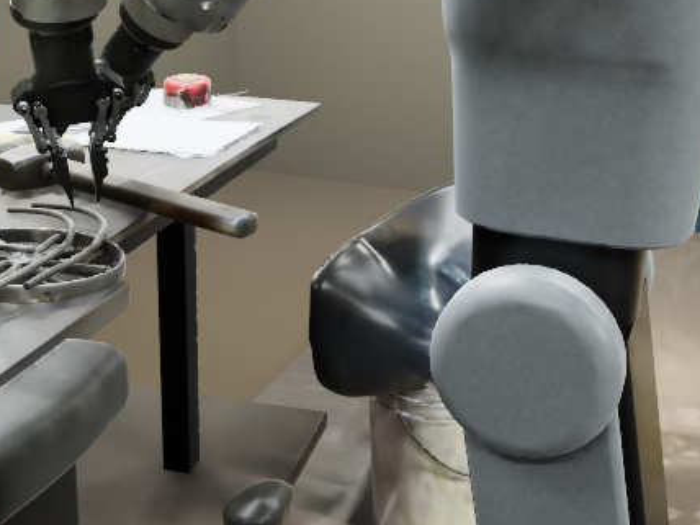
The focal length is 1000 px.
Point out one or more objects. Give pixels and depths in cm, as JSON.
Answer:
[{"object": "hammer", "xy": [246, 223], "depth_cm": 95.0}, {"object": "curved metal rod", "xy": [7, 280], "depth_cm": 76.1}, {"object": "white paper sheet", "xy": [198, 138], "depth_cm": 130.0}]

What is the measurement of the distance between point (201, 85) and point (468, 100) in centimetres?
84.5

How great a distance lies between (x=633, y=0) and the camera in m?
0.622

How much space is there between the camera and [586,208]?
708 millimetres

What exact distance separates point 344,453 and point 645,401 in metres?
1.560

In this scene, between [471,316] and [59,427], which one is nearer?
[59,427]

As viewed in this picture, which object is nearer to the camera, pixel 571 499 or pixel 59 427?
pixel 59 427

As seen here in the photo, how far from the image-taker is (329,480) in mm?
2225

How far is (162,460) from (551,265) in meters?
1.214

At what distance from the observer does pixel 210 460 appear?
1819 millimetres

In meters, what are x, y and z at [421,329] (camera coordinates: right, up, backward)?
(0.130, -0.121, -1.820)

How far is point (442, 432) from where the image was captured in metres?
1.881

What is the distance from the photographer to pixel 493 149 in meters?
0.720

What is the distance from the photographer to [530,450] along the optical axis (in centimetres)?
73.5

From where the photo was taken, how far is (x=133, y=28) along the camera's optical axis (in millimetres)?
924

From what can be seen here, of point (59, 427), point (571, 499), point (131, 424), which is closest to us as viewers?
point (59, 427)

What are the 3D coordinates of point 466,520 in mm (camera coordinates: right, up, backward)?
(229, -501, -1977)

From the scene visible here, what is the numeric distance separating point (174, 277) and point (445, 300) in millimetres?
504
